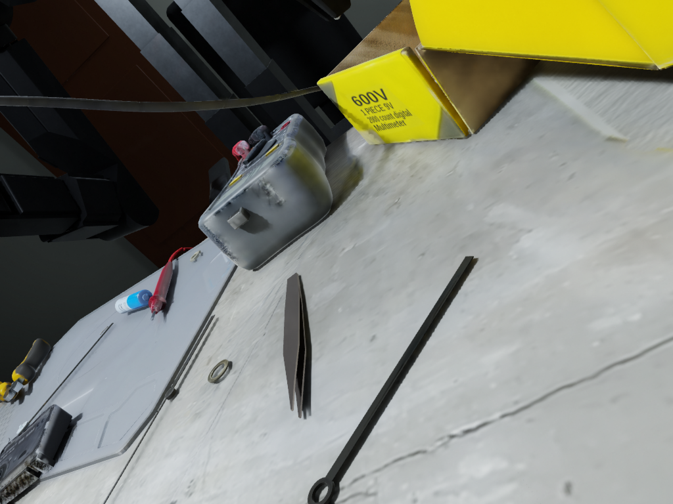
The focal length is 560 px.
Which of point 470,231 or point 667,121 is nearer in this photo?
point 667,121

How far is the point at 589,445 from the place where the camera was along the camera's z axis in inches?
4.95

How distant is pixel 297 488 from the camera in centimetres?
18.2

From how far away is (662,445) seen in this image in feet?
0.379

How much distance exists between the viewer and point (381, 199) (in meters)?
0.309

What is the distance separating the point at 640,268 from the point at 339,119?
6.025ft

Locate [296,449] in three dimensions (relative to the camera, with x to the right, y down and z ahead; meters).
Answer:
(-0.014, 0.070, 0.197)

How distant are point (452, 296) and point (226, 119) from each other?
80.9cm

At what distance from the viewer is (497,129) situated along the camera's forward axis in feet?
0.902

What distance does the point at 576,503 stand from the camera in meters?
0.119

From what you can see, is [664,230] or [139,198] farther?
[139,198]

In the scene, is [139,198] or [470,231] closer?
[470,231]

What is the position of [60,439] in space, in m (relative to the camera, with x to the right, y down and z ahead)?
(-0.176, 0.120, 0.357)

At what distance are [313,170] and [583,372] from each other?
0.233m

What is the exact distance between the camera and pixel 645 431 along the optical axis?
0.120 metres

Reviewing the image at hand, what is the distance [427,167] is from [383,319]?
0.364ft

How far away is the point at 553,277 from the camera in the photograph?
0.173m
